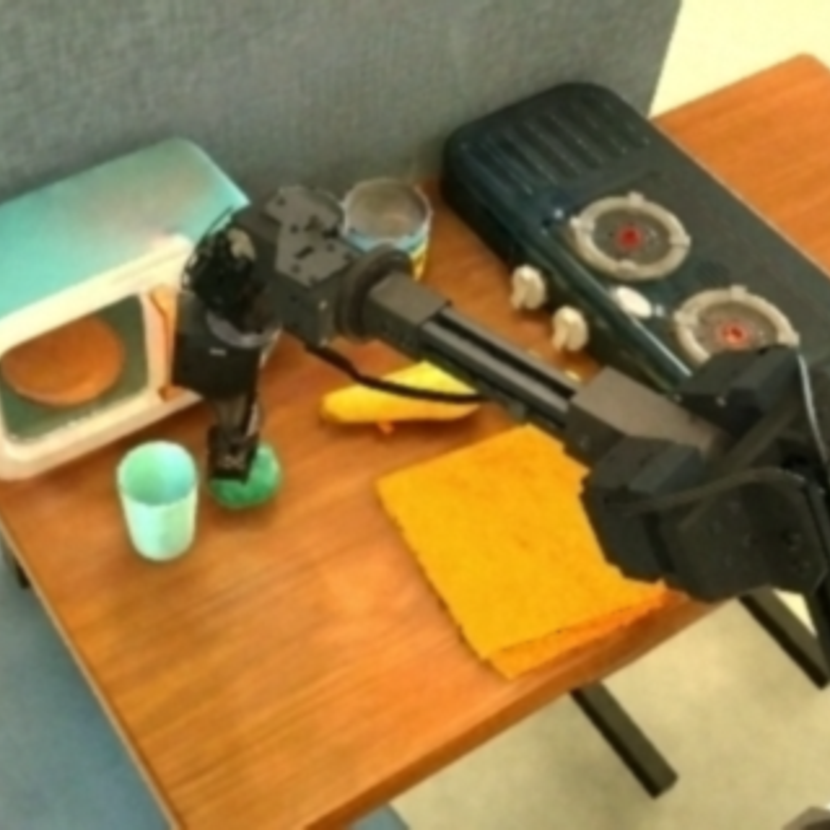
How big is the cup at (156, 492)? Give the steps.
Physical size ~ 7.8 cm
Edge pixels: (156, 440), (156, 559)
Size in pixels = 559 - 440 = 119 px
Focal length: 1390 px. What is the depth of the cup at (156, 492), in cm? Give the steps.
Depth = focal length * physical size / size in pixels = 1390 * 7.8 / 119 = 91.1 cm
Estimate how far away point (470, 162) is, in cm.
108.0
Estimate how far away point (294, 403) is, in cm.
98.0
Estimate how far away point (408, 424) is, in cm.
97.3
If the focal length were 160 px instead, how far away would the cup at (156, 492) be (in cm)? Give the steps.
Depth = focal length * physical size / size in pixels = 160 * 7.8 / 119 = 10.5 cm
